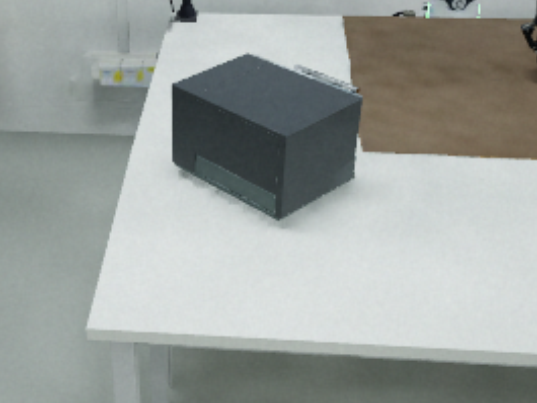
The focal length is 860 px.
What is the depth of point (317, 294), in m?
1.43
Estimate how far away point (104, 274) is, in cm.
148.2
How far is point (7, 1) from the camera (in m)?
3.17
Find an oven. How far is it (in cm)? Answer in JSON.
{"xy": [304, 120], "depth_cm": 151.4}
